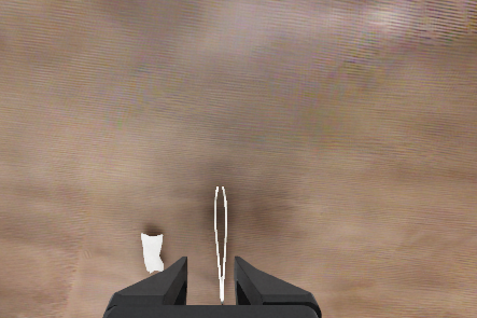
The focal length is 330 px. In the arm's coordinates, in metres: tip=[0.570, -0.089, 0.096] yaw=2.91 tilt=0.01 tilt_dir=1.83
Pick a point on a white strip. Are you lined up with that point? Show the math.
White strip: pixel (152, 246)
Where the gripper would land: (210, 243)
Error right in the image: about -0.037 m
Error up in the image: about 0.001 m
Image right, in the arm's axes = (cos(yaw), sin(yaw)) = (cos(2.91), sin(2.91)) = (-0.973, 0.230)
Image up, in the arm's axes = (-sin(yaw), cos(yaw)) = (-0.230, -0.973)
Move = error right * image right + error up * image up = -0.037 * (-0.973, 0.230) + 0.001 * (-0.230, -0.973) = (0.036, -0.009) m
Goal = tip + move = (0.570, -0.089) + (0.036, -0.009) = (0.606, -0.098) m
Length of the move = sqrt(0.036^2 + (-0.009)^2) = 0.037 m
Lined up (within 0.02 m)? 0.037 >= 0.02, so no
